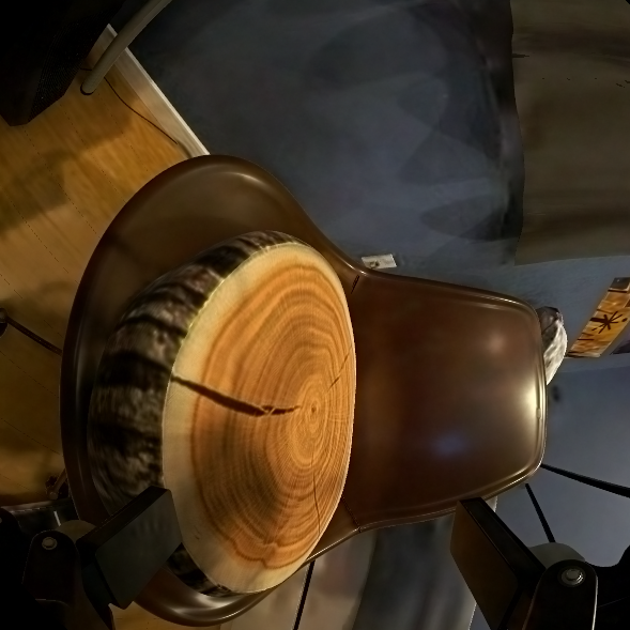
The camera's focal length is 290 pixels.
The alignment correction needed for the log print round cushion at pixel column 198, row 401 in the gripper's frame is 0.071 meters to the left and 0.021 meters up.
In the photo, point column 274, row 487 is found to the left of the gripper.
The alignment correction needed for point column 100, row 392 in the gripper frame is 0.125 meters to the left and 0.024 meters up.
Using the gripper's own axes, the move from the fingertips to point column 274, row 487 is 0.046 meters to the left, 0.070 meters down and 0.135 meters forward.
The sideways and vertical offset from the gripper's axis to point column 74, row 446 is 0.177 meters to the left and 0.025 meters down.
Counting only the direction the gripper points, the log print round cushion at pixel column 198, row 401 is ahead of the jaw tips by 0.064 meters.
